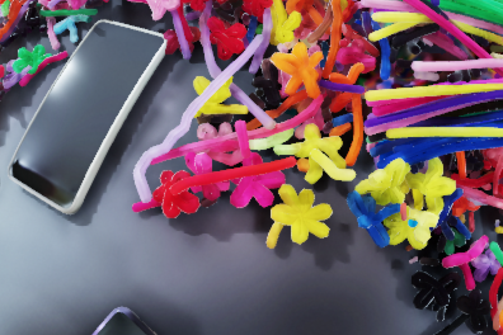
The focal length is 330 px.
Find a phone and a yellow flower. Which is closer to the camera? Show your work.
Phone: at (111, 71), depth ≈ 23.6 cm
Yellow flower: at (304, 213), depth ≈ 20.7 cm
Compare the depths: 20.7 < 23.6
Answer: yellow flower
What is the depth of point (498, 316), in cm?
20.2
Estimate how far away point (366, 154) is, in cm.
23.8
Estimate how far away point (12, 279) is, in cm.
21.2
